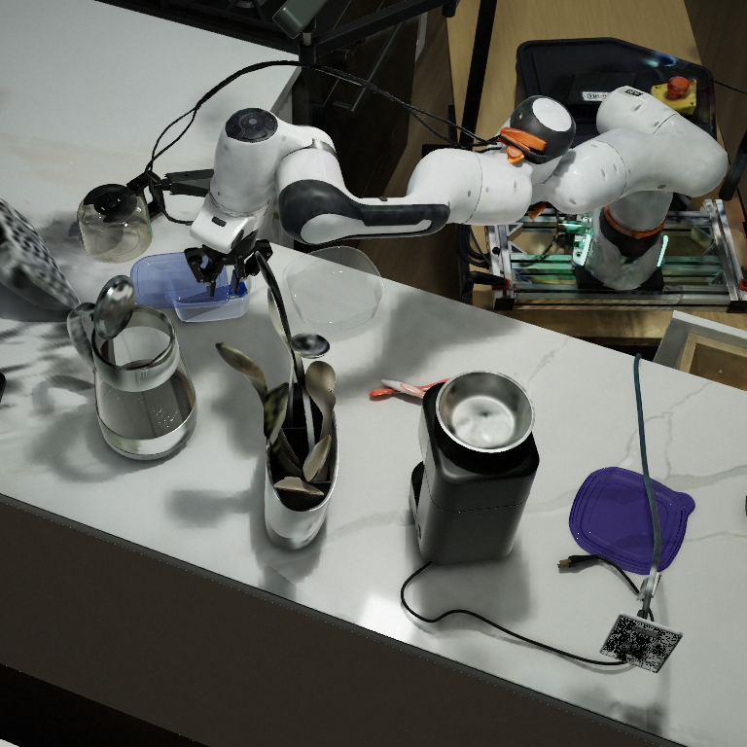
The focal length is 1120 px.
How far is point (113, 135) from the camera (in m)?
2.196
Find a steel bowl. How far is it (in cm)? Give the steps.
Pixel: (486, 402)
Edges: (435, 411), (534, 411)
Apparent size = 534 - 435 = 99 px
Physical size ≈ 13.5 cm
Distance from the camera = focal length * physical size / apparent size = 1120 * 13.5 / 99 = 152.7 cm
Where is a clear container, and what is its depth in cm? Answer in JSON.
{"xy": [337, 304], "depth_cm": 197.2}
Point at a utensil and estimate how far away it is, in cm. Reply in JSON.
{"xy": [319, 370], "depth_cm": 164.7}
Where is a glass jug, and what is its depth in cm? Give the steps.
Pixel: (122, 343)
Edges: (94, 379), (180, 350)
Apparent size = sqrt((180 - 94)^2 + (379 - 350)^2) = 91 px
Physical size ≈ 13.6 cm
Distance from the camera = focal length * physical size / apparent size = 1120 * 13.6 / 91 = 167.4 cm
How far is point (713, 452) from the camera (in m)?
1.830
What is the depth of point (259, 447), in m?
1.794
